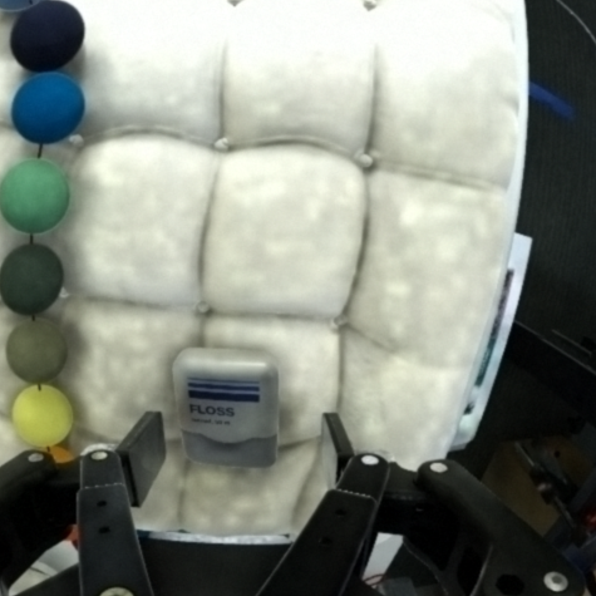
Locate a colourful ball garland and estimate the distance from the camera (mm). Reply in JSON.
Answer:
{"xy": [44, 407], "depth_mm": 124}

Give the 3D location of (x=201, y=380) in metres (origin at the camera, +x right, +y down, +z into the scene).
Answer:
(-0.035, 0.030, 0.128)

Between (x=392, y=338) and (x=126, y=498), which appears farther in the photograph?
(x=392, y=338)

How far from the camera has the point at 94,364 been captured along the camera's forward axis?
0.429 feet

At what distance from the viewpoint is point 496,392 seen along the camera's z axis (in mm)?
1161

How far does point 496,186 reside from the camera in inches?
5.13

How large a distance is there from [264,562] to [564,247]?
4.528ft

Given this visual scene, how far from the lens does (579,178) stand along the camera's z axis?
3.215 ft

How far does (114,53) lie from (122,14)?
0.016 m

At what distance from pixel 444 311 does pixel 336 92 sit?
89mm

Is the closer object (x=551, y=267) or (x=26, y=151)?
(x=26, y=151)

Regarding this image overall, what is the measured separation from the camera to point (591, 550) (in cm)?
38.1

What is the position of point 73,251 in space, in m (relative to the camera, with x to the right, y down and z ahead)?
(-0.085, -0.019, 0.120)

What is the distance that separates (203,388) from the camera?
0.129m

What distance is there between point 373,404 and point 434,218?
79 mm

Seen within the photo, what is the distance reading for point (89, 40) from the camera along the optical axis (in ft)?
0.323

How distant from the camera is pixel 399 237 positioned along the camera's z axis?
129 millimetres
